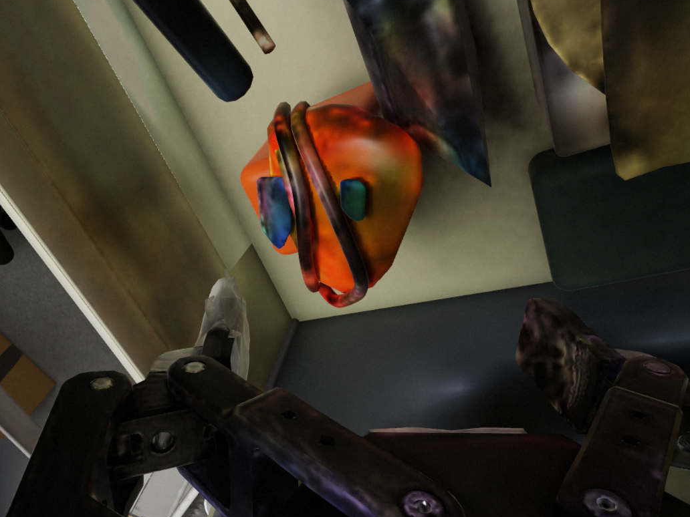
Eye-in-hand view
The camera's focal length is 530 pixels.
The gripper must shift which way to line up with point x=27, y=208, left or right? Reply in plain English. From what I can see, left.
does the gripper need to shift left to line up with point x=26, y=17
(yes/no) yes
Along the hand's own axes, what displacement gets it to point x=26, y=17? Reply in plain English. Go 15.4 centimetres left, 9.2 centimetres up and 13.8 centimetres forward.
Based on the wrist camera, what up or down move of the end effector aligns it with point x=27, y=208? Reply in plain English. Should be 1.2 centimetres up.
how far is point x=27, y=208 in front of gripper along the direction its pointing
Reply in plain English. Roughly 7.7 centimetres.
